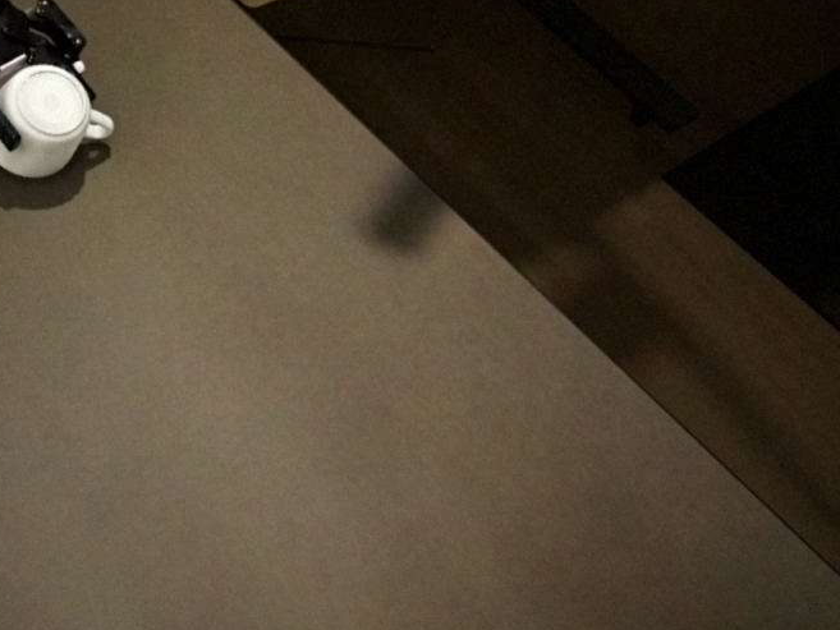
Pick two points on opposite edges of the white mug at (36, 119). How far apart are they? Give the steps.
True size ≈ 9.1 cm
Edges: (5, 83), (69, 159)
Apparent size = √((69 − 5)² + (159 − 83)²) = 99 px
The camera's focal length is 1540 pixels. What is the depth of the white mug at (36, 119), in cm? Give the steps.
Distance = focal length × true size ÷ apparent size = 1540 × 9.1 ÷ 99 = 141.6 cm
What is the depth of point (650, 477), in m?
1.303
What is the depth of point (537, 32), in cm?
305.7
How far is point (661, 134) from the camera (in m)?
2.922
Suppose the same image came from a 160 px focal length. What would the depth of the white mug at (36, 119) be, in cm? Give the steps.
Distance = focal length × true size ÷ apparent size = 160 × 9.1 ÷ 99 = 14.7 cm
